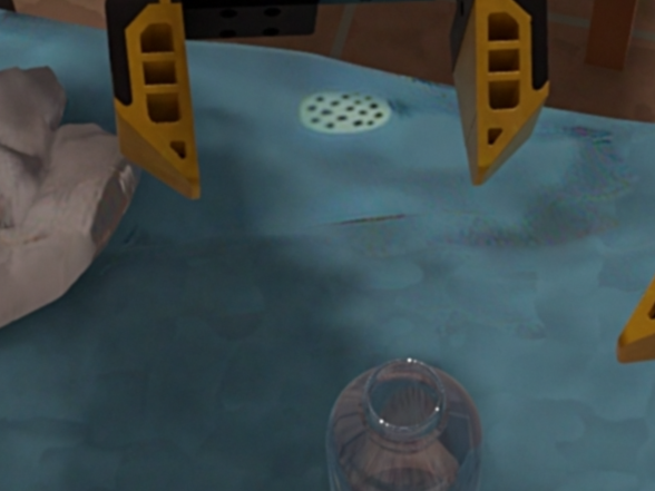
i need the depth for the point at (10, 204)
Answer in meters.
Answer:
0.691
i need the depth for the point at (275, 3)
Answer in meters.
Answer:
0.631
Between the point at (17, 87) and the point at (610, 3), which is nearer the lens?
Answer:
point at (17, 87)
